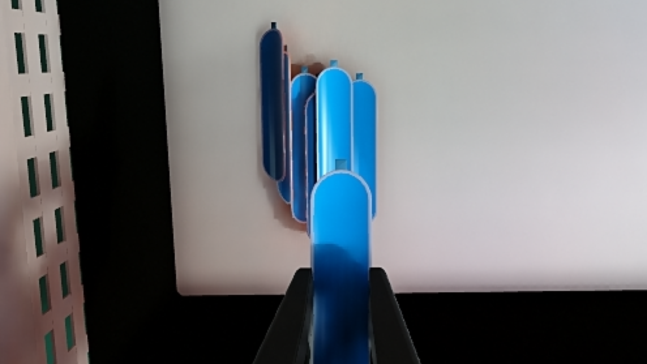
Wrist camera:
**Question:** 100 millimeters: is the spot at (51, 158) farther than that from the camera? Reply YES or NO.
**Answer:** YES

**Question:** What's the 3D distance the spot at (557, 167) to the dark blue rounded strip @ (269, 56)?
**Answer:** 128 millimeters

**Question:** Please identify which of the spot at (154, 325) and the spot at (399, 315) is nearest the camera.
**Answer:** the spot at (399, 315)

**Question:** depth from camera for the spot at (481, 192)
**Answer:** 224 millimeters

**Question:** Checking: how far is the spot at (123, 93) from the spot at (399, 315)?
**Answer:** 138 millimeters

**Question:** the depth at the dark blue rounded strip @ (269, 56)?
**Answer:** 214 millimeters

